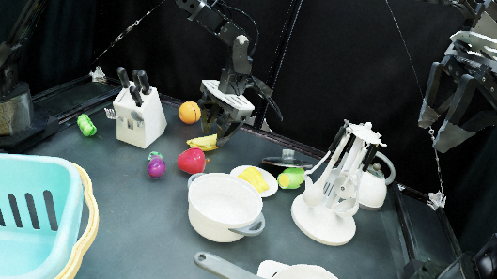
farther target (the teal basket seen at [34, 267], the kettle seen at [377, 190]): The kettle
grip width for the white pot seen at [216, 193]: 115 mm
the white kitchen utensil depth estimate: 432 mm
